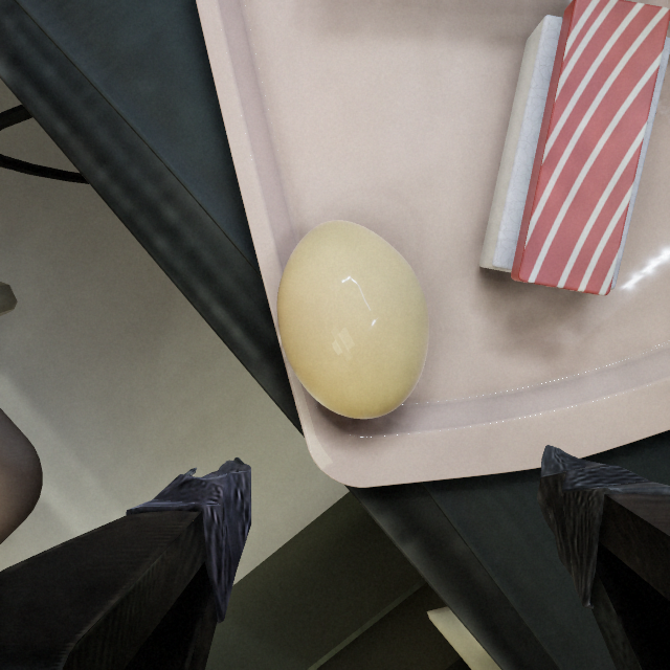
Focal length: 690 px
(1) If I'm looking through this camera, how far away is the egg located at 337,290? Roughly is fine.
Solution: About 0.18 metres.
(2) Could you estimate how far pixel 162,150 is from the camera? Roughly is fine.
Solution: About 0.22 metres.
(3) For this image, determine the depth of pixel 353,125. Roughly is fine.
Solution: About 0.22 metres.
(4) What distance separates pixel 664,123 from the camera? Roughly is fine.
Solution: About 0.21 metres.
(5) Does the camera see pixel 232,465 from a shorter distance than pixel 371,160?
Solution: Yes.
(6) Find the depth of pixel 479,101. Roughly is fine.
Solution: About 0.21 metres.
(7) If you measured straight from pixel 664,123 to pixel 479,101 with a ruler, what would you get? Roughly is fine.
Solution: About 0.06 metres.
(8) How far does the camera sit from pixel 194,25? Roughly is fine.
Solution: About 0.22 metres.
